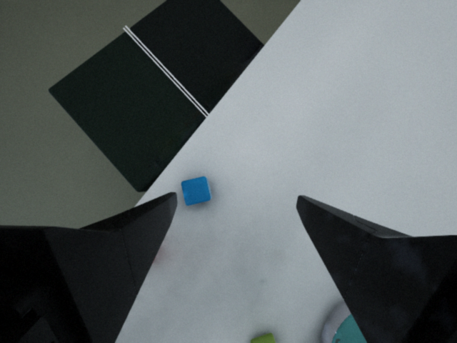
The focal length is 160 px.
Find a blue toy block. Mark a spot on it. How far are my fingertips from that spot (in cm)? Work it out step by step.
Where the fingertips would meet: at (237, 201), depth ≈ 11.2 cm
Blue toy block: at (195, 191), depth ≈ 15.8 cm
Forward = object depth − fingertip depth = 15.8 − 11.2 = 4.6 cm
Right of the fingertips ≈ -4.0 cm
Down from the fingertips ≈ -0.1 cm
Total distance = √(forward² + right² + down²) = √(4.6² + (-4.0)² + (-0.1)²) = 6.1 cm
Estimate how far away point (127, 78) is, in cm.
51.8
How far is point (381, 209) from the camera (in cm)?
19.0
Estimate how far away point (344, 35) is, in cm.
21.0
